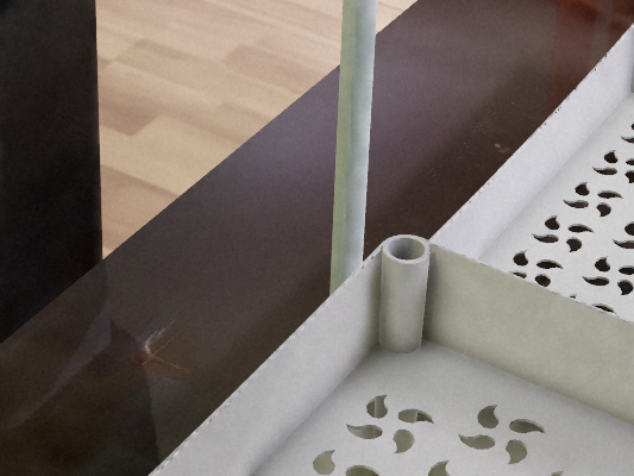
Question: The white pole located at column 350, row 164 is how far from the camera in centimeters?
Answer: 76.1 centimetres

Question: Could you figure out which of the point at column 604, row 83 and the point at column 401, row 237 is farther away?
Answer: the point at column 604, row 83

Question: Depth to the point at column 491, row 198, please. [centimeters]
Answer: 93.9 centimetres

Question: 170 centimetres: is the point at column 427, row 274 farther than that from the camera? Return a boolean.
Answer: false

